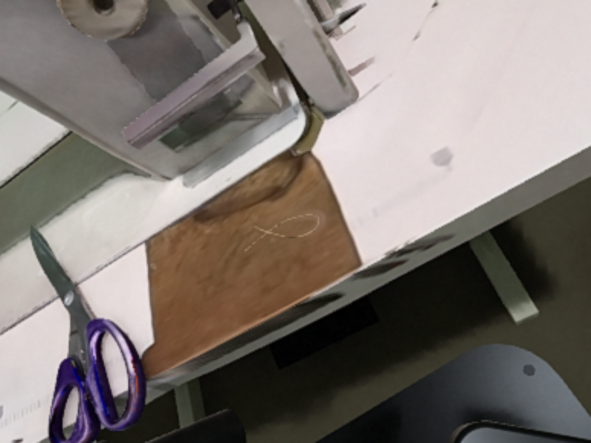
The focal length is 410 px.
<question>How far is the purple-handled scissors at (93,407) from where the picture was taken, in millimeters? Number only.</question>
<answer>299</answer>
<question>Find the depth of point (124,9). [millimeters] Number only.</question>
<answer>214</answer>
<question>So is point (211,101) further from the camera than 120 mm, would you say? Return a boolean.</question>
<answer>true</answer>
